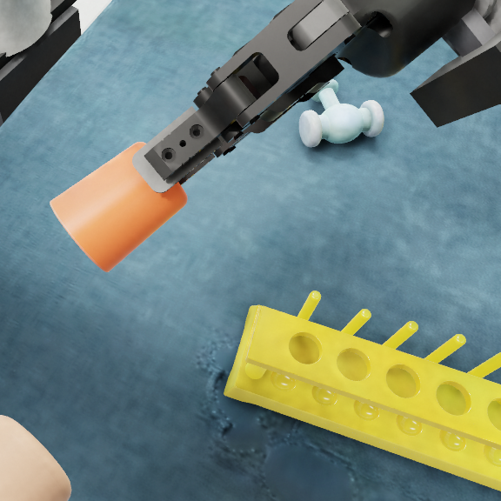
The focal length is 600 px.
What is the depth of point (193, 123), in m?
0.263
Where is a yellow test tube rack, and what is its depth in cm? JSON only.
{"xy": [397, 399], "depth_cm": 37.3}
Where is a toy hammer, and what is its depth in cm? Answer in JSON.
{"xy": [344, 123], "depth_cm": 55.0}
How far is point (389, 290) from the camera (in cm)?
50.5
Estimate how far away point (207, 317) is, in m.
0.488
